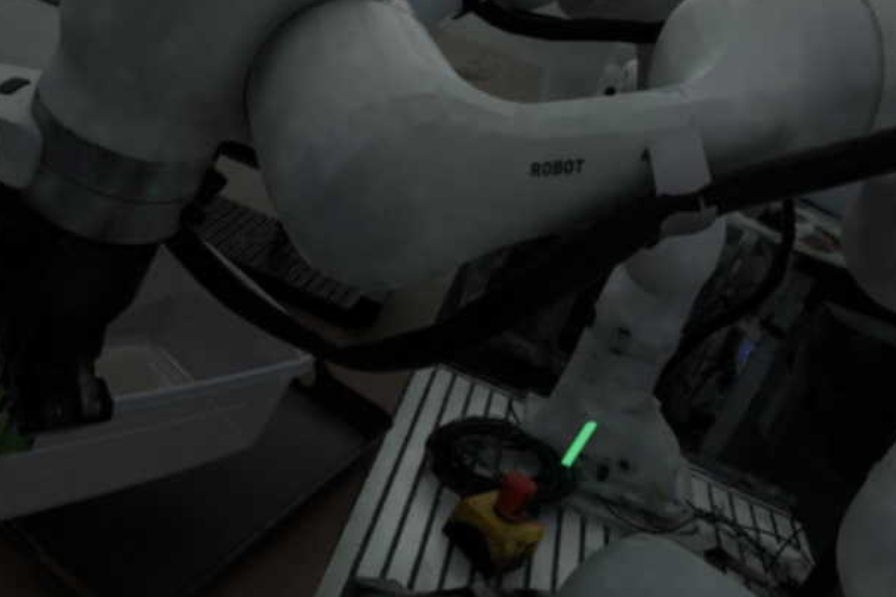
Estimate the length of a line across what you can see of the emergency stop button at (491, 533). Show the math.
Actual span ≈ 9.4 cm
Endpoints: (466, 555), (530, 500)
Span in the image = √((530 - 466)² + (555 - 500)²) = 84 px
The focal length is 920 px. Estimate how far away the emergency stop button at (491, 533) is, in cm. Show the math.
Distance from the camera = focal length × actual span / span in the image = 920 × 9.4 / 84 = 103.0 cm
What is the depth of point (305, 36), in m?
0.389
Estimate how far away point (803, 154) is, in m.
0.389
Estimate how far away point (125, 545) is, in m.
0.693
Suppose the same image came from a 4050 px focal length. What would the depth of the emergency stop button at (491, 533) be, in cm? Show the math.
Distance from the camera = focal length × actual span / span in the image = 4050 × 9.4 / 84 = 453.2 cm
